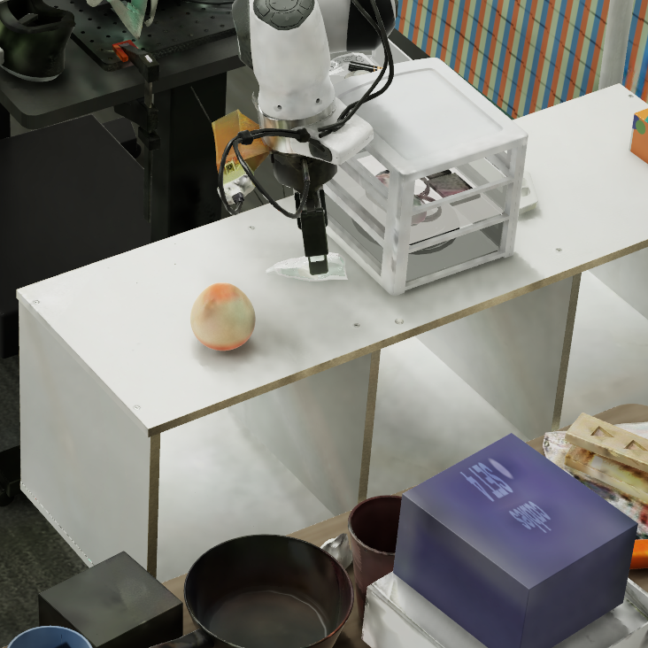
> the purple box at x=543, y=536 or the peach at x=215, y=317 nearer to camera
Pretty sure it's the purple box.
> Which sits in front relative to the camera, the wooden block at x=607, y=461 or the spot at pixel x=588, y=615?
the spot at pixel x=588, y=615
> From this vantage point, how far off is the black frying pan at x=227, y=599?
2.79 meters, roughly.
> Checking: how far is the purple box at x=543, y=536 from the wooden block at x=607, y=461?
They're about 0.47 meters apart.
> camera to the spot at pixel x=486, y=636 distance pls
Roughly 2.55 meters from the viewpoint.
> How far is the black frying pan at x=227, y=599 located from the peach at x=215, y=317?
Approximately 0.35 meters.
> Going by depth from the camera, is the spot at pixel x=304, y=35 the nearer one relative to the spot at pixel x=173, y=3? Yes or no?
Yes.
